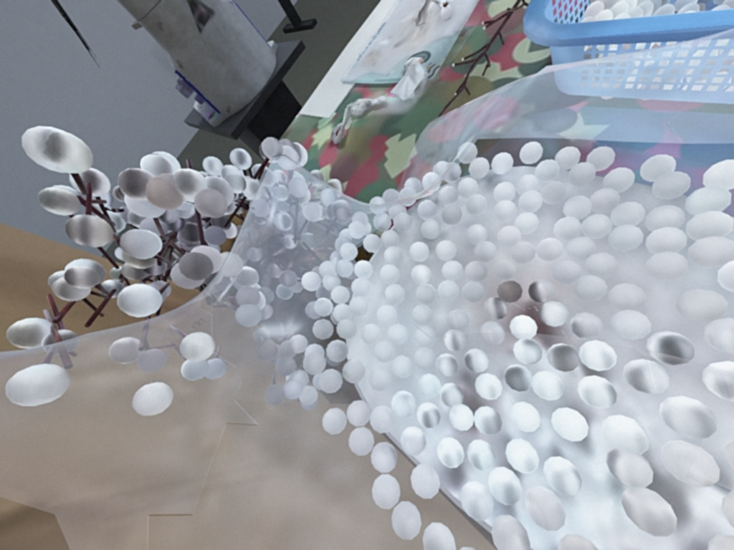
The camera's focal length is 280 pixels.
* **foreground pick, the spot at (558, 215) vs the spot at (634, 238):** the spot at (634, 238)
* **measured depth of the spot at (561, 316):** 0.132 m
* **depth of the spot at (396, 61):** 0.335 m
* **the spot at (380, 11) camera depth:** 0.401 m
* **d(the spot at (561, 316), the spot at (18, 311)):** 0.334 m
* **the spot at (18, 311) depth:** 0.188 m
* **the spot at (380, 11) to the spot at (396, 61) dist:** 0.141 m
